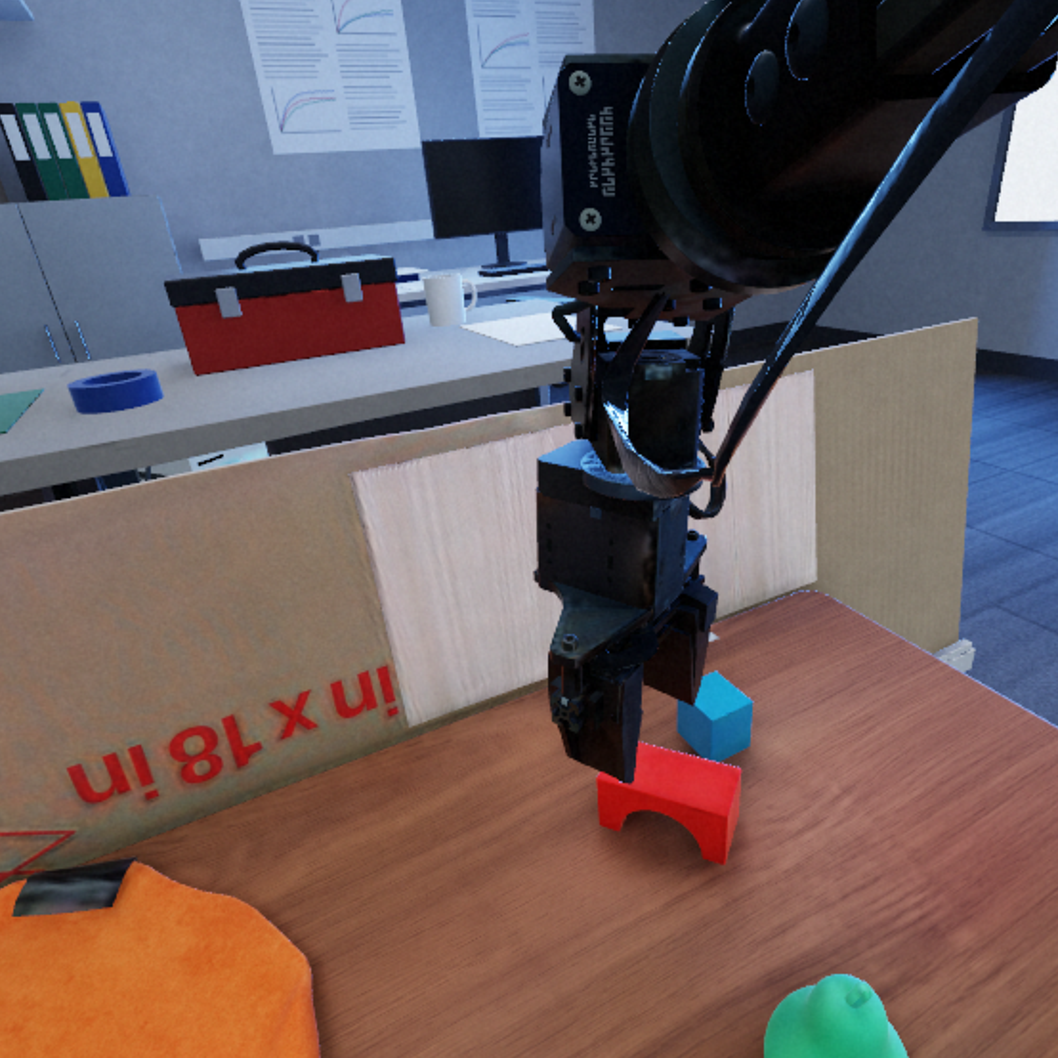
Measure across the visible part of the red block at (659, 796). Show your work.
Actual size ≈ 6.2 cm
Endpoints: (595, 779), (736, 817)
Apparent size = √((736 − 595)² + (817 − 779)²) = 146 px
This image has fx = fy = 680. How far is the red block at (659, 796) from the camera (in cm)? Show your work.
Depth = focal length × actual size / apparent size = 680 × 6.2 / 146 = 28.9 cm
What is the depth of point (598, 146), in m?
0.119
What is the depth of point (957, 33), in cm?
6.9
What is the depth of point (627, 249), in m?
0.126
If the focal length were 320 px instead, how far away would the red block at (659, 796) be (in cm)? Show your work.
Depth = focal length × actual size / apparent size = 320 × 6.2 / 146 = 13.6 cm
